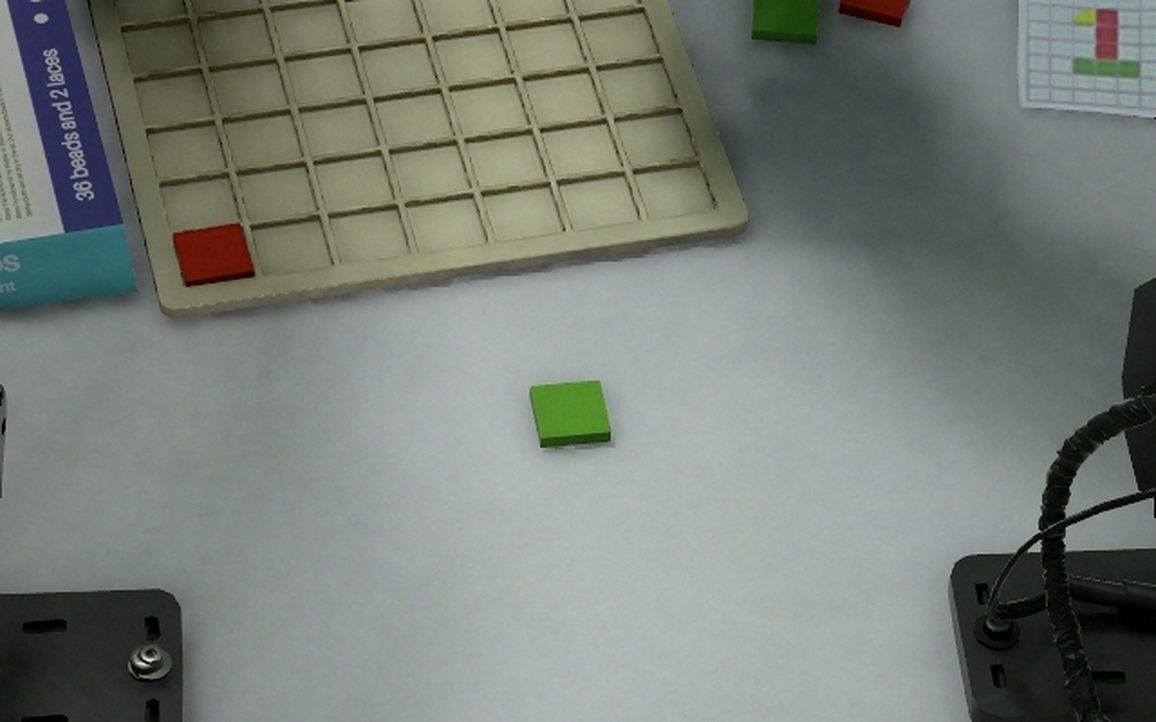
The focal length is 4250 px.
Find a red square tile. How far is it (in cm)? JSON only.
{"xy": [214, 262], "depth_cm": 153.1}
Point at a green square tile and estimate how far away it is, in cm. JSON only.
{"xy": [553, 417], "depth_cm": 149.1}
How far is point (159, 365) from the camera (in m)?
1.508
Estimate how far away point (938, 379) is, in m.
1.519
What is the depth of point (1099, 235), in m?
1.571
